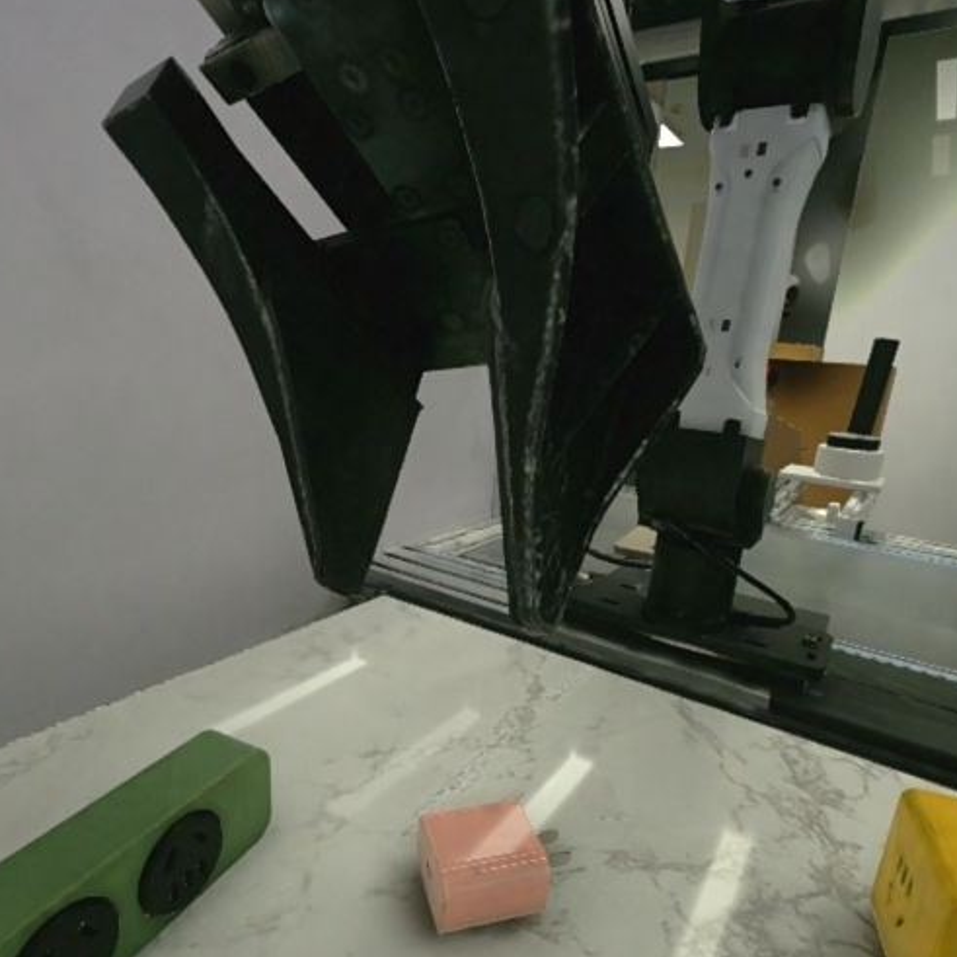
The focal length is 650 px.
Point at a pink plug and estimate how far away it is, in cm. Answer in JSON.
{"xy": [509, 862], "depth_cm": 24.3}
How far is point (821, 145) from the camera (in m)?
0.392
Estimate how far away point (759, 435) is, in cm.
42.6
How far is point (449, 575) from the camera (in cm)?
61.2
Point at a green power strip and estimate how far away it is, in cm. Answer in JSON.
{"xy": [178, 811], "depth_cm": 23.1}
